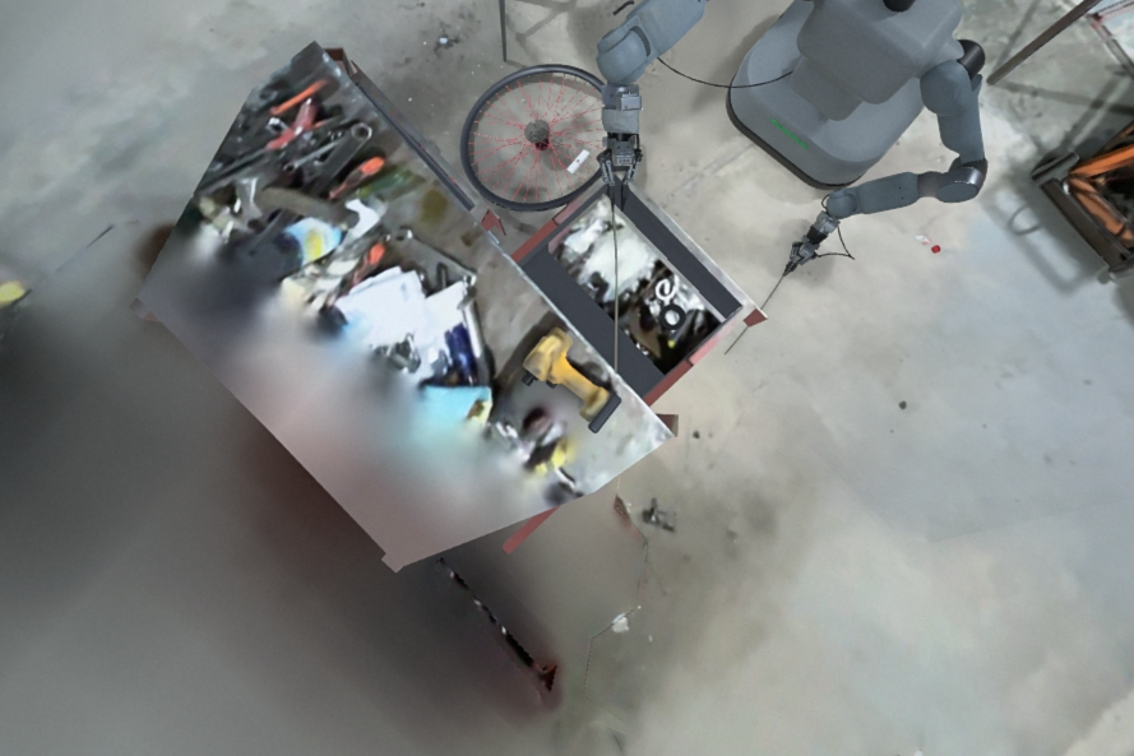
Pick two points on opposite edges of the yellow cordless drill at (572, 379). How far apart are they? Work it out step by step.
Real span: about 19.3 cm
Opposite edges: (533, 349), (613, 411)
Apparent span = sqrt((613 - 533)^2 + (411 - 349)^2) = 101 px
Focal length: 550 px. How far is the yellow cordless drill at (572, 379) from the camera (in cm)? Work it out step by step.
Distance = focal length * real span / apparent span = 550 * 19.3 / 101 = 105.1 cm
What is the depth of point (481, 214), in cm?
122.4
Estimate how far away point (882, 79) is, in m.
1.37
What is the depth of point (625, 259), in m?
1.25
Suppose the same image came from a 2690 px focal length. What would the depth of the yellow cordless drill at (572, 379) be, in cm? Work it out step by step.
Distance = focal length * real span / apparent span = 2690 * 19.3 / 101 = 514.0 cm
